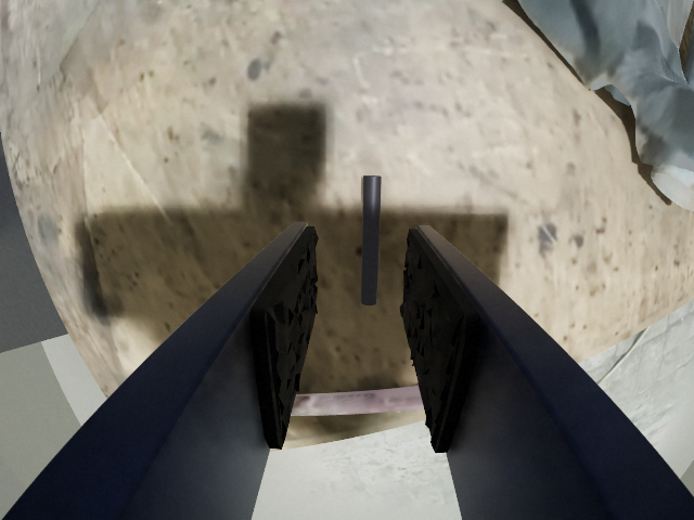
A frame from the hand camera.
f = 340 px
(1) distance from camera to the small dark stick @ (371,246) (centimeters)? Round it.
Solution: approximately 11 cm
(2) what depth is pixel (375,287) at
(in centimeters) Round it.
Solution: approximately 12 cm
(3) Out of pixel (18,231) and pixel (424,307), which is closer in?
Solution: pixel (424,307)
(4) Depth ordering question: pixel (259,297) in front of pixel (549,31) relative to the camera? (Y/N)
Solution: Y
